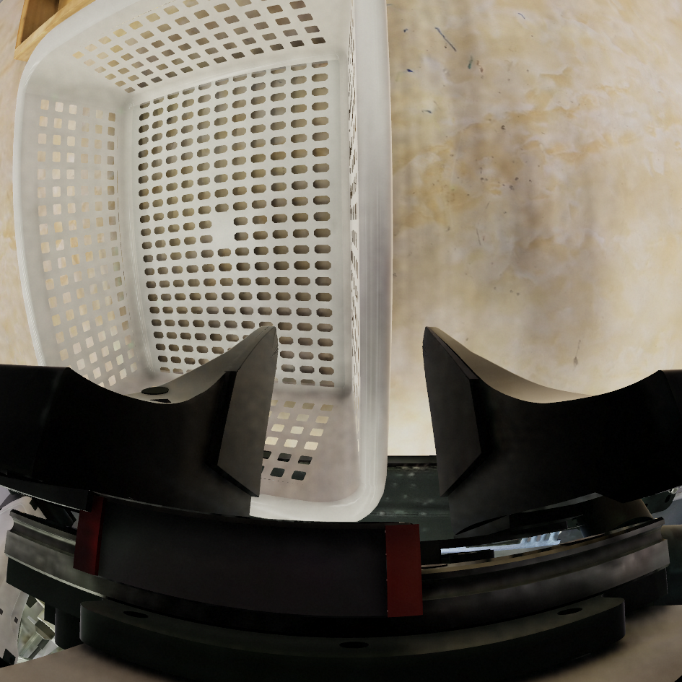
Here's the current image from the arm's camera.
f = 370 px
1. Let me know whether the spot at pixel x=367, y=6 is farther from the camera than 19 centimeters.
no
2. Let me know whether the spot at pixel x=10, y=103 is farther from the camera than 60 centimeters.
no
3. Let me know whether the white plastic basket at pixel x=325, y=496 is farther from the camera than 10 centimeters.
yes
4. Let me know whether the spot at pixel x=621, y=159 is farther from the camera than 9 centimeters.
yes
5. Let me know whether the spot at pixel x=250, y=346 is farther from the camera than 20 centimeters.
no
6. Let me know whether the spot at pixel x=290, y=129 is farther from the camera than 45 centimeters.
no
